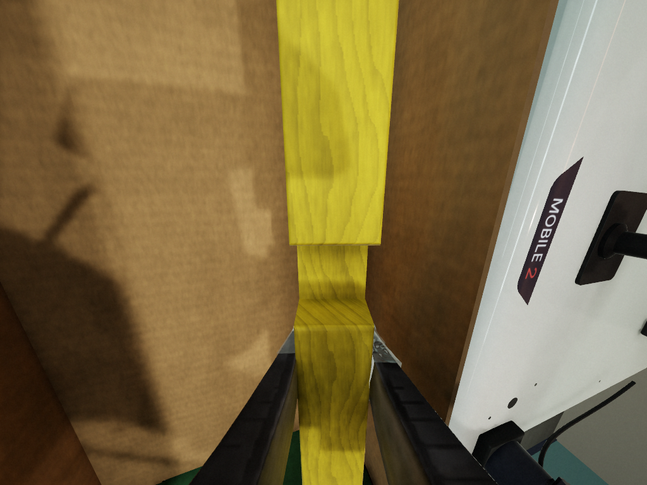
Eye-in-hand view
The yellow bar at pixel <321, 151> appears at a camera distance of fifty-one millimetres.
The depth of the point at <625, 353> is three hundred ninety-five millimetres.
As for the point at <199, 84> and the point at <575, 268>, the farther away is the point at <575, 268>.
